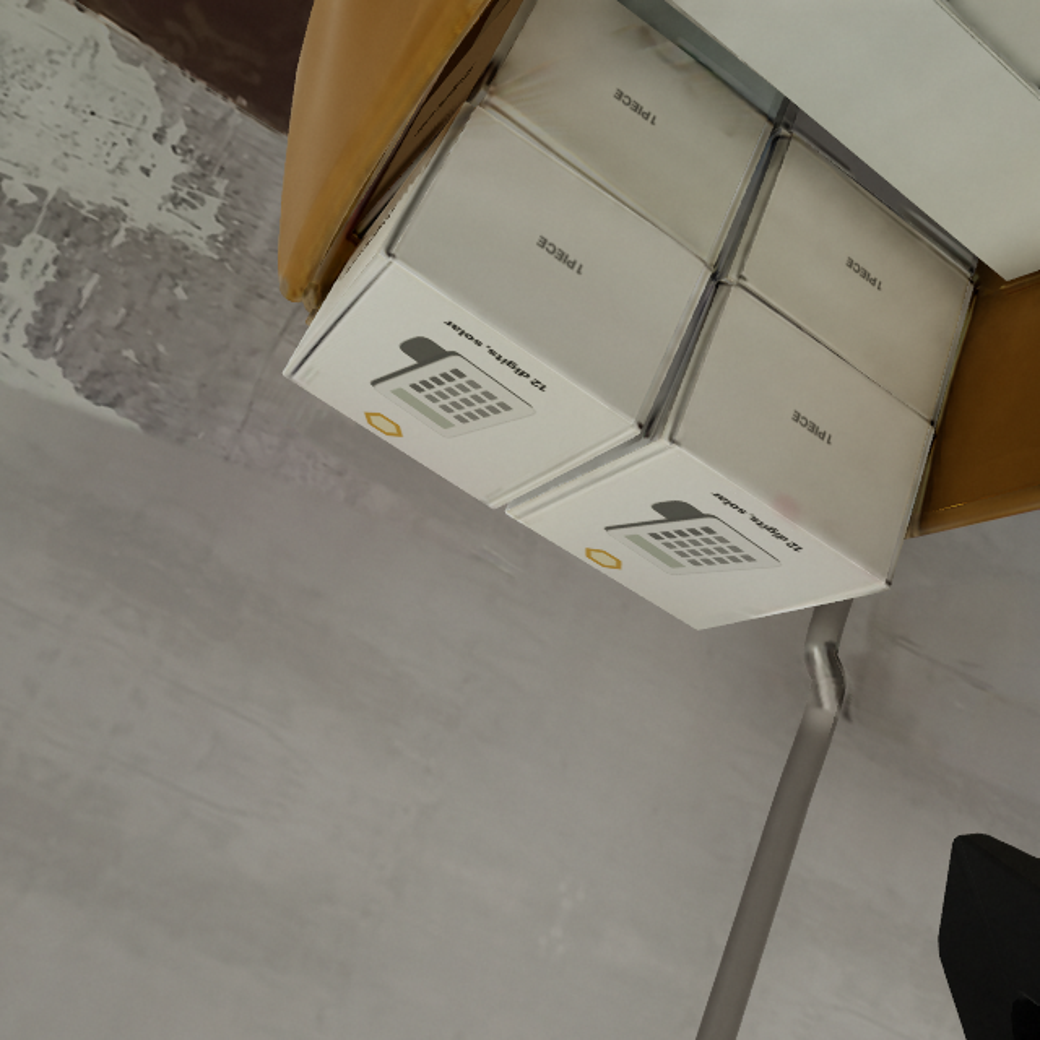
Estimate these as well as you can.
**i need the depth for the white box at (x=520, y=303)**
From the lens, the white box at (x=520, y=303) is about 483 mm away.

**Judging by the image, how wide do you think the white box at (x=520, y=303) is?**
The white box at (x=520, y=303) has a width of 142 mm.

